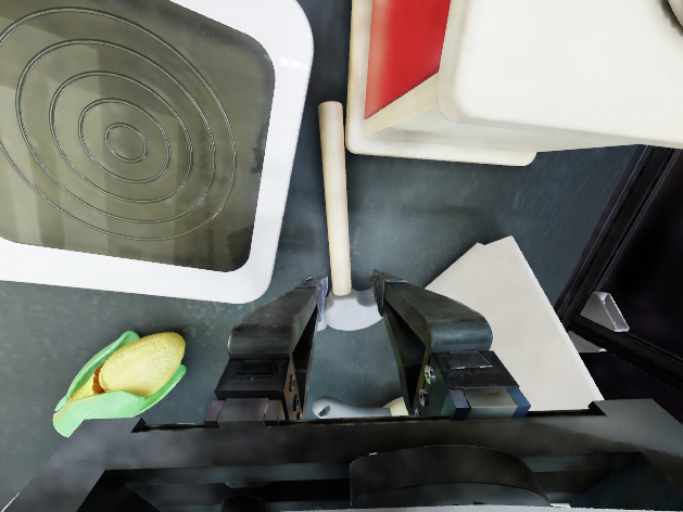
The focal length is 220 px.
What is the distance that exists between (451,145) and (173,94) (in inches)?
6.26

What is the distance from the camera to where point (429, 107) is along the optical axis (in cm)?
7.5

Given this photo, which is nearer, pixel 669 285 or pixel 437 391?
pixel 437 391

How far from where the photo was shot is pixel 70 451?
0.171 ft

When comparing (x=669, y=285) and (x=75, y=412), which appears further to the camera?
(x=669, y=285)

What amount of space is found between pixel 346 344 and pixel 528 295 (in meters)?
0.146

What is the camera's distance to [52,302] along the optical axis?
0.145 m

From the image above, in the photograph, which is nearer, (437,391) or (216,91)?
(437,391)

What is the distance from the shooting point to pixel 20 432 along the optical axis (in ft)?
0.560

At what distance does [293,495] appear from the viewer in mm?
62

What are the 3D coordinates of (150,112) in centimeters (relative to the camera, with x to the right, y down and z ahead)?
(-8.3, -6.3, 9.8)

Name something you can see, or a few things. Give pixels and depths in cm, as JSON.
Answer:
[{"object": "hammer", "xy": [365, 312], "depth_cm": 17.0}]

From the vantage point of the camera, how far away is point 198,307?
168 millimetres

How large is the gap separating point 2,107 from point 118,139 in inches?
1.46

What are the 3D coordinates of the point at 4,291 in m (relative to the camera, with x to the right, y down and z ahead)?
(-0.209, 0.022, 0.137)

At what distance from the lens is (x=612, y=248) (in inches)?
8.72

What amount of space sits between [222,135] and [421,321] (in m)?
0.119

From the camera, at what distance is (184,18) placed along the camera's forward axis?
91mm
